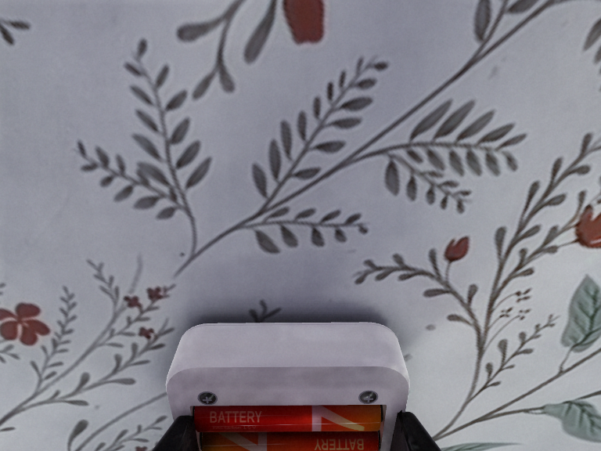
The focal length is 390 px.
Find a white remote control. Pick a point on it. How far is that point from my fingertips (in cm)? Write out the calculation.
Where the fingertips would meet: pixel (295, 436), depth ≈ 9.4 cm
White remote control: pixel (355, 366), depth ≈ 8.4 cm
Forward = object depth - fingertip depth = 8.4 - 9.4 = -1.0 cm
Right of the fingertips ≈ 1.3 cm
Down from the fingertips ≈ -2.0 cm
Distance = √(forward² + right² + down²) = √((-1.0)² + 1.3² + (-2.0)²) = 2.6 cm
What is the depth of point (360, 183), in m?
0.085
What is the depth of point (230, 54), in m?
0.074
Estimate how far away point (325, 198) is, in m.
0.087
